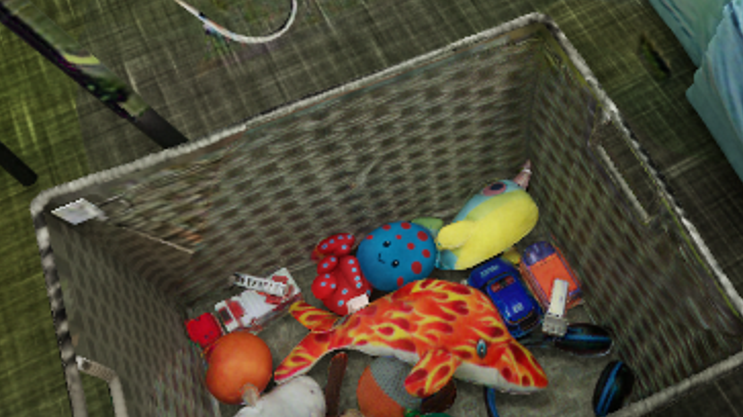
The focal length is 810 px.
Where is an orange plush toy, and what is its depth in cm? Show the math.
Position in the image: (422, 309)
Opposite edges: (411, 282), (411, 394)
Size in the image = 394 - 282 = 112 px
Actual size ≈ 12.2 cm
Distance = focal length * actual size / size in the image = 810 * 12.2 / 112 = 88.2 cm
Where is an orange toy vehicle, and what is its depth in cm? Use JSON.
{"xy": [551, 283], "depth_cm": 95.3}
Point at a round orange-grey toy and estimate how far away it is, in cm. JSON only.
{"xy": [379, 381], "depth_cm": 88.1}
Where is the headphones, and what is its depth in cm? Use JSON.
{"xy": [592, 338], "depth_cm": 91.0}
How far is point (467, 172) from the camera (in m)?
0.992
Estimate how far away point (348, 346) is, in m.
0.922
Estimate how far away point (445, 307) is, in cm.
89.2
